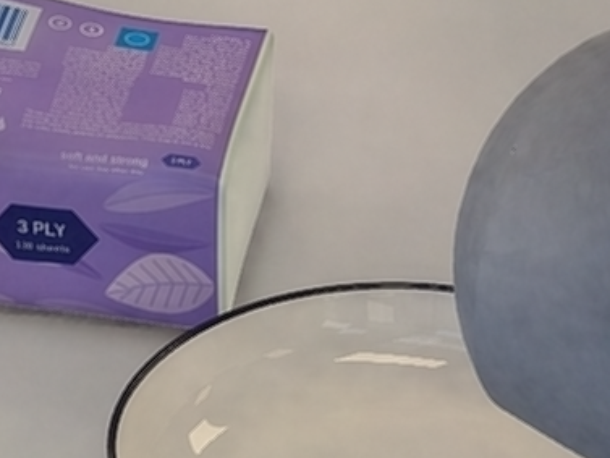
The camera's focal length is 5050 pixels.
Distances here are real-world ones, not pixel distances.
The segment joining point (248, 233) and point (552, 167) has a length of 0.6 m.
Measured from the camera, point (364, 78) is 1.8 m away.
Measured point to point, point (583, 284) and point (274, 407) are 0.5 m apart.
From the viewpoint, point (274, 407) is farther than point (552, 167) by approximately 0.5 m.
